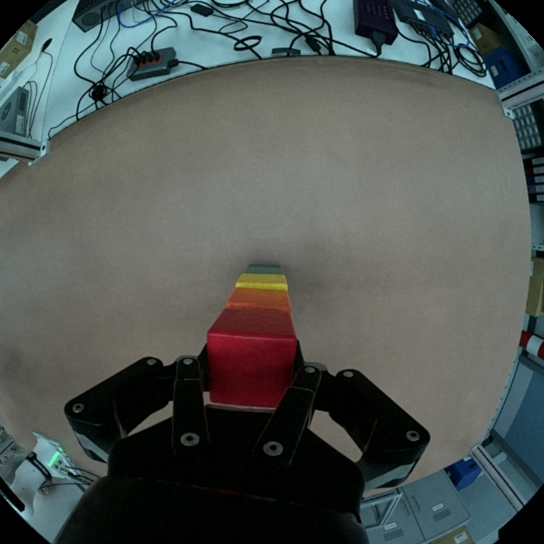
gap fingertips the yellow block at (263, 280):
9.7 centimetres
